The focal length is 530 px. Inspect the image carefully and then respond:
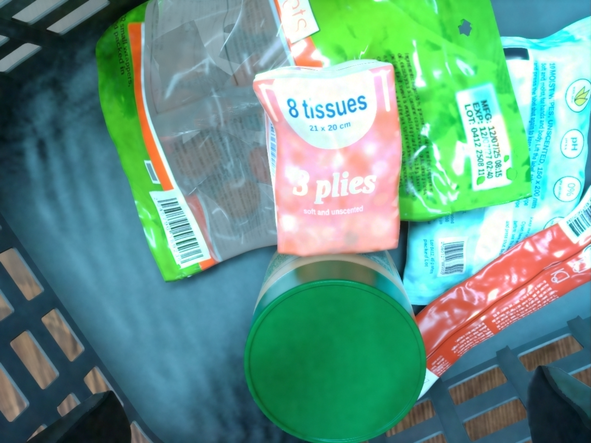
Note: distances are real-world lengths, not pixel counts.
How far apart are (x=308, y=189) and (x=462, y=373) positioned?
134 millimetres

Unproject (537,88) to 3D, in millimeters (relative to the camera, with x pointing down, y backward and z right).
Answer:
(-53, -214, 97)

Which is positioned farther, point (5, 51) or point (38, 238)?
point (38, 238)

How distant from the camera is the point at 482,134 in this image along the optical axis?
20.5cm

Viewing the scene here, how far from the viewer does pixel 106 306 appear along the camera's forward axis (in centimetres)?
28.2

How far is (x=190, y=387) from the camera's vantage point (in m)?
0.292

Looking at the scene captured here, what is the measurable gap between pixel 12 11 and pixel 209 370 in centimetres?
19.2

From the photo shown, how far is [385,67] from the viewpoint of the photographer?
18.1 centimetres

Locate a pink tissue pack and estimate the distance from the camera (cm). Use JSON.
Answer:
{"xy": [358, 169], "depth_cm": 19.3}

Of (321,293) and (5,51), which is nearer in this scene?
(321,293)

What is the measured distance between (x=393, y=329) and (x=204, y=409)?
0.152 meters

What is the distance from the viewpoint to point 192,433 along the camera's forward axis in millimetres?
293

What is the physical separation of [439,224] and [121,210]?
0.155 m

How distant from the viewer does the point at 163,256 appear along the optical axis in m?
0.253

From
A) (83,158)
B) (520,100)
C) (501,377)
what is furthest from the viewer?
(501,377)

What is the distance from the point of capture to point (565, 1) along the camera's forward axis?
23.7 centimetres

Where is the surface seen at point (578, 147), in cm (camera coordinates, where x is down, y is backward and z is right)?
(-3.1, -22.0, 11.7)

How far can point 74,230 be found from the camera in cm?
27.4
